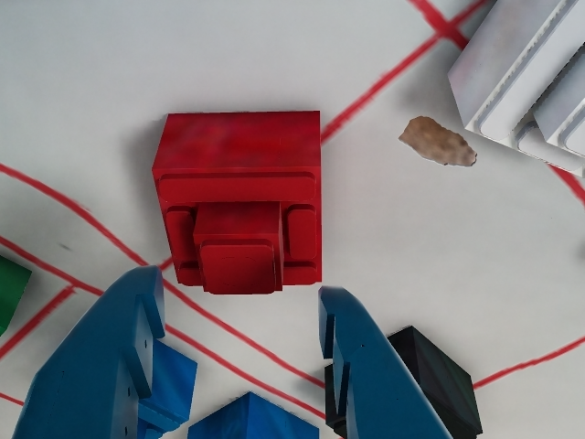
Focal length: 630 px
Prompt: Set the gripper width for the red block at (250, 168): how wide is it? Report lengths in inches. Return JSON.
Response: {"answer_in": 1.3}

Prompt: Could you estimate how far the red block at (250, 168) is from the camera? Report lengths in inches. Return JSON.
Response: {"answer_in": 4.7}

